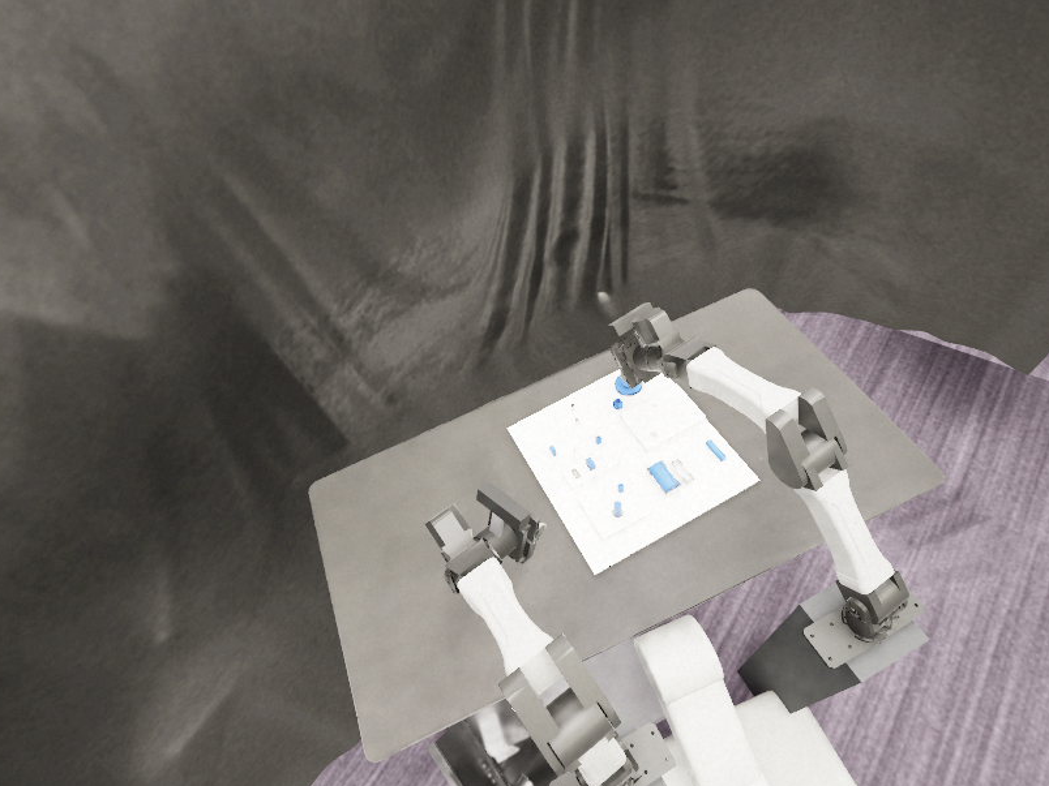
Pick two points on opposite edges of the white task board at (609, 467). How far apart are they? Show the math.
Real size ≈ 38.0 cm
Opposite edges: (550, 501), (703, 414)
Apparent size = √((703 − 550)² + (501 − 414)²) = 176 px
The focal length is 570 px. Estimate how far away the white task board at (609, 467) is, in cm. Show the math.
Distance from the camera = focal length × real size ÷ apparent size = 570 × 38.0 ÷ 176 = 123.1 cm
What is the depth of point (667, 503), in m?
1.159
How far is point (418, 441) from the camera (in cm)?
135.8
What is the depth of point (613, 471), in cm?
122.0
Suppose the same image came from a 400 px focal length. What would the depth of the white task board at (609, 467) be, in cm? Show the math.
Distance from the camera = focal length × real size ÷ apparent size = 400 × 38.0 ÷ 176 = 86.4 cm
